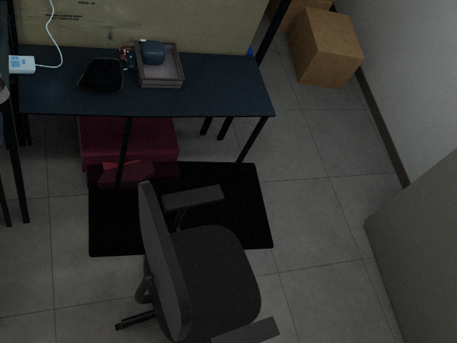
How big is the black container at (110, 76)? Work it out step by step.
True span ≈ 16.5 cm
Endpoints: (81, 75), (122, 75)
Span in pixels = 122 − 81 = 41 px
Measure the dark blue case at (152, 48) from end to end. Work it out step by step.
True span ≈ 11.5 cm
Endpoints: (152, 40), (152, 65)
Span in pixels = 65 − 40 = 25 px
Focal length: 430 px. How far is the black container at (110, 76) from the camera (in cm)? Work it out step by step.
Distance from the camera = focal length × true span ÷ span in pixels = 430 × 16.5 ÷ 41 = 173.0 cm
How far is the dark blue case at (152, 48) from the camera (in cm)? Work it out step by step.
Distance from the camera = focal length × true span ÷ span in pixels = 430 × 11.5 ÷ 25 = 197.8 cm
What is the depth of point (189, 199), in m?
1.774
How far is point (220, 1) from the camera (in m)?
1.941
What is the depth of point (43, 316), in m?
2.006
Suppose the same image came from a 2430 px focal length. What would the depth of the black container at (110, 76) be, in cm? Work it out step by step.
Distance from the camera = focal length × true span ÷ span in pixels = 2430 × 16.5 ÷ 41 = 977.9 cm
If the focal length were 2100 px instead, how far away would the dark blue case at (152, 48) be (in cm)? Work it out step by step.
Distance from the camera = focal length × true span ÷ span in pixels = 2100 × 11.5 ÷ 25 = 966.0 cm
